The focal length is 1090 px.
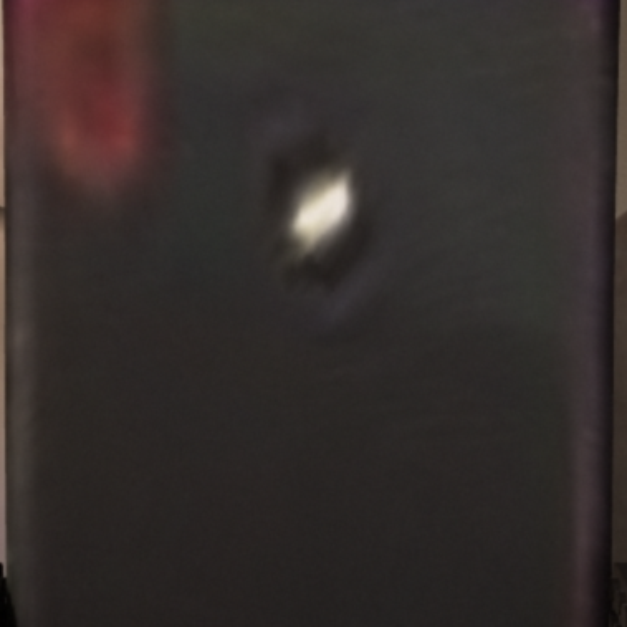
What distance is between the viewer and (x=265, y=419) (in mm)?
145

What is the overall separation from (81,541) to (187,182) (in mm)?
50

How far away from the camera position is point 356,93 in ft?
0.47

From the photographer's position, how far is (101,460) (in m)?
0.15

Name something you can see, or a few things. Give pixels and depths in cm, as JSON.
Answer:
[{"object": "black rounded rectangular panel", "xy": [391, 273], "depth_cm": 14.3}]

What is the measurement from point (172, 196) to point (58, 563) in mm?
52

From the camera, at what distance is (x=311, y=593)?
0.15 metres

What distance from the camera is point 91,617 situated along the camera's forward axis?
0.15 metres

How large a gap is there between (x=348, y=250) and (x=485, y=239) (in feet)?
0.06

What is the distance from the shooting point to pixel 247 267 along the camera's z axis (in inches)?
5.67

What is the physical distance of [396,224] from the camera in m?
0.14

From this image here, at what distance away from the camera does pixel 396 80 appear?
0.464 feet

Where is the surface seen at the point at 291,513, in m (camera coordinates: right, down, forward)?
(-0.003, 0.027, 0.146)

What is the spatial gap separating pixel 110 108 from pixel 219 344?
3.4 centimetres

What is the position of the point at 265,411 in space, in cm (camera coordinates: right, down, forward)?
(-0.6, 1.3, 14.5)
